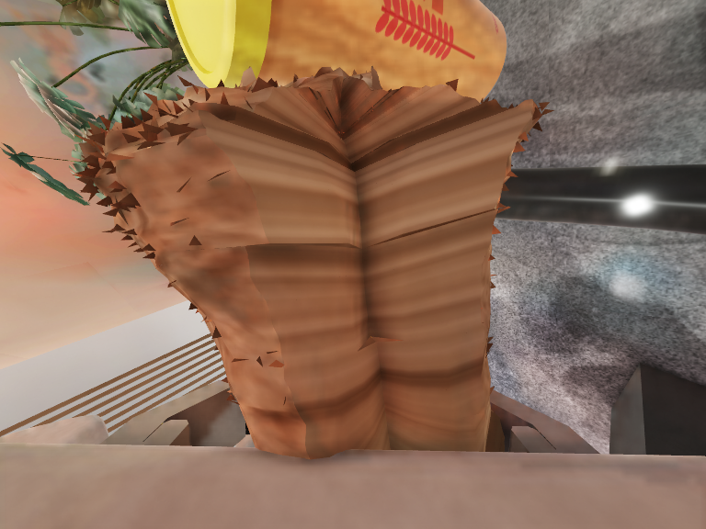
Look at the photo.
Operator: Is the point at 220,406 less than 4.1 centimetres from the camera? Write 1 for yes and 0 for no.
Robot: 0
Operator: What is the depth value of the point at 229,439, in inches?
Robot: 2.6
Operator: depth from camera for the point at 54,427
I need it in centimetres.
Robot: 16.8
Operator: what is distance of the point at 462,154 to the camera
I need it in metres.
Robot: 0.034
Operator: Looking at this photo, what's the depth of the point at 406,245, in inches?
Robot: 1.5
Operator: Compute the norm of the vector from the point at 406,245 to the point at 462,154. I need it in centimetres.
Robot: 1.6
